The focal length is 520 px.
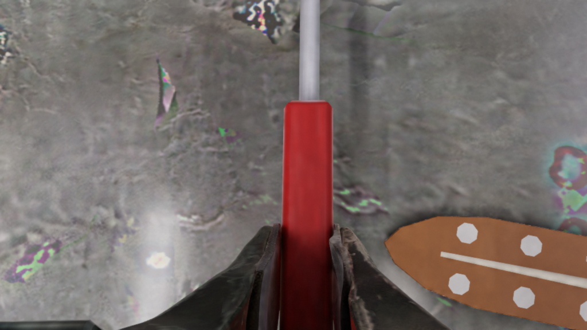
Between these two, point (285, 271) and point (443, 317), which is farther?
point (443, 317)

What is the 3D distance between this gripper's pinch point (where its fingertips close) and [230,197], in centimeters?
6.0

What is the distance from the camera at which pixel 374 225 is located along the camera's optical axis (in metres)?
0.190

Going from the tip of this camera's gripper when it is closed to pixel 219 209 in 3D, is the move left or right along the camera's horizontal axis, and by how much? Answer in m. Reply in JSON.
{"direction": "left", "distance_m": 0.032}

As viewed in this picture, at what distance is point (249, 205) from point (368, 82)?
0.066 meters

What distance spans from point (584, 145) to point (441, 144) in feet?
0.168

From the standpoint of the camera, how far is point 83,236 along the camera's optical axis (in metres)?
0.199

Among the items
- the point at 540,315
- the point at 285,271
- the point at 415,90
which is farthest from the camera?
the point at 415,90

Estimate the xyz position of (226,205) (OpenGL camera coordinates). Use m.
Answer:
(-0.025, -0.016, -0.196)

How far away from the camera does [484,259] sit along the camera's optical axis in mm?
181

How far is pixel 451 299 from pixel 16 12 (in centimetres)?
20.7

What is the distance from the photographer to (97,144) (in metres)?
0.204

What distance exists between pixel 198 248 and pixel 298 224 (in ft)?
0.227

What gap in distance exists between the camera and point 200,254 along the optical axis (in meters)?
0.194

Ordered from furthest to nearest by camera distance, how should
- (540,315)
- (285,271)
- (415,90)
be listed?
(415,90) → (540,315) → (285,271)

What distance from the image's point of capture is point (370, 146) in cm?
19.5

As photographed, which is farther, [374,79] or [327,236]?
[374,79]

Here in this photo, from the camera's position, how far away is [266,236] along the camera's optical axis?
0.132m

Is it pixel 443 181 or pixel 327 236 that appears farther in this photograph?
pixel 443 181

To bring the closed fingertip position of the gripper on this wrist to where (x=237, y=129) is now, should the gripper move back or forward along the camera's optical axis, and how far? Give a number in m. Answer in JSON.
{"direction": "forward", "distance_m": 0.058}

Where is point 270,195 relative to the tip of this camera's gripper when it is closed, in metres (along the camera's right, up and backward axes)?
(-0.013, 0.002, -0.053)

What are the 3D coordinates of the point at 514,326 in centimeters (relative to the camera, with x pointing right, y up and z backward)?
(7.7, -5.6, -18.1)

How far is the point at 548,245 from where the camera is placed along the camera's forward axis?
0.589 ft

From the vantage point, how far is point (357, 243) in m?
0.125

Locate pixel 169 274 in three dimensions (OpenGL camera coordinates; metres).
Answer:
(-0.046, -0.041, -0.194)

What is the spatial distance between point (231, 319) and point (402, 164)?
0.125m

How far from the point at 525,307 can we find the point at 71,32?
0.664 feet
